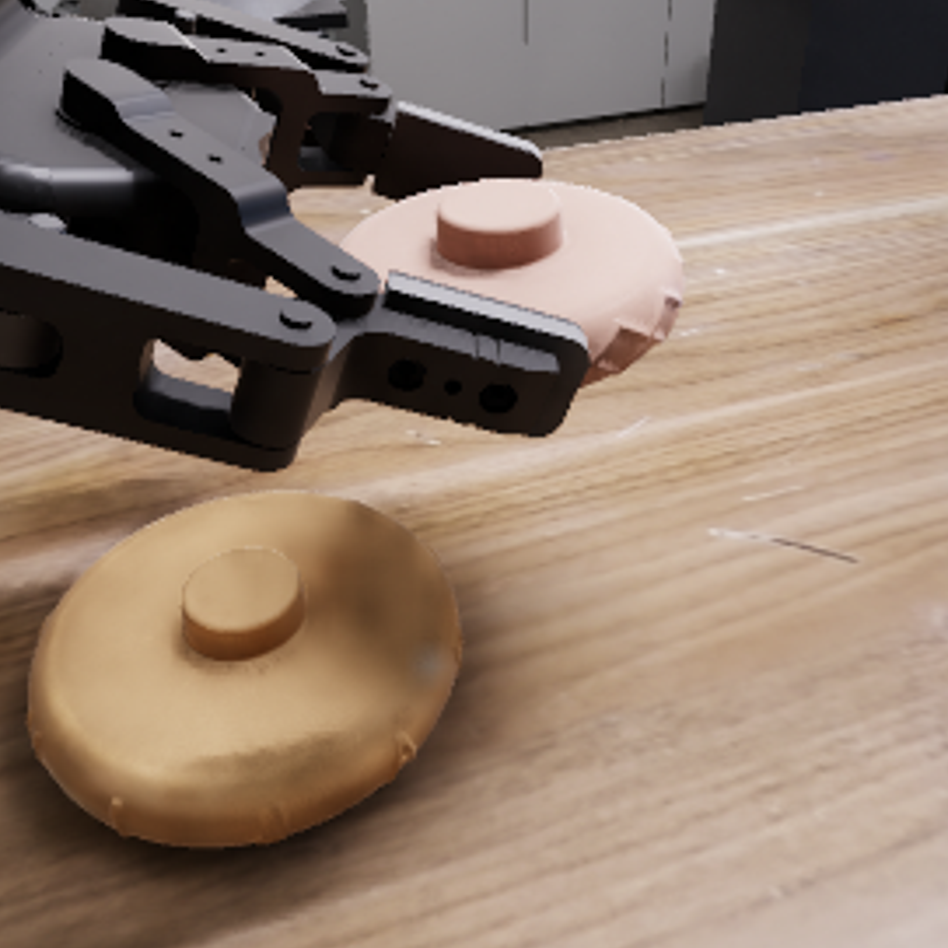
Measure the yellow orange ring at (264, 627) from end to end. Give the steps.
Actual span ~ 8.9 cm
Edges: (32, 668), (458, 668)
Span in the image = 458 - 32 = 426 px
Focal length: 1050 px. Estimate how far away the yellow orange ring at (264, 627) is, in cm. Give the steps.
Distance = focal length * actual span / span in the image = 1050 * 8.9 / 426 = 21.9 cm
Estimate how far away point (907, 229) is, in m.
0.429
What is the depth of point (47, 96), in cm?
18.6
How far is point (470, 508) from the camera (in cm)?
28.8
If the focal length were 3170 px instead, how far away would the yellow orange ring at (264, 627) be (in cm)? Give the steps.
Distance = focal length * actual span / span in the image = 3170 * 8.9 / 426 = 66.2 cm
